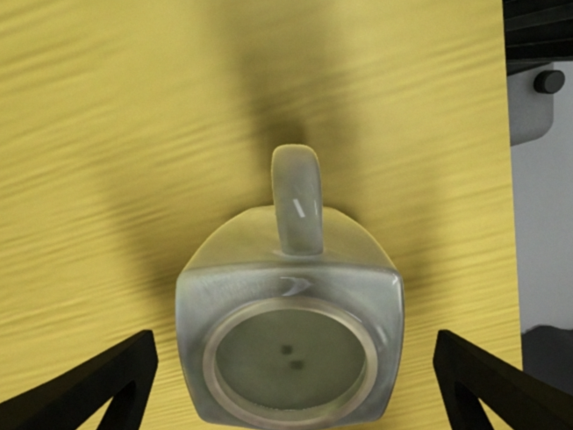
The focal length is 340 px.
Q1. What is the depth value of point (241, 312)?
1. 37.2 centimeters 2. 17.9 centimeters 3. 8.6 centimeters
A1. 3

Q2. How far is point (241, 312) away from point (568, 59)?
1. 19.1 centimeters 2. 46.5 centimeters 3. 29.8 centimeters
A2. 2

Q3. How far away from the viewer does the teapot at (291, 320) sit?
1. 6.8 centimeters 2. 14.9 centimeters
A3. 2

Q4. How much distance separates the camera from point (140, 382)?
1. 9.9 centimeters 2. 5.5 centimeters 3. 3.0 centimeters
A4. 1

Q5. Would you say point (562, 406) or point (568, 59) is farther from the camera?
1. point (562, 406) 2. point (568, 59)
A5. 2

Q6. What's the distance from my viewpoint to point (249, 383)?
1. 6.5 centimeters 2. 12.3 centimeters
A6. 2

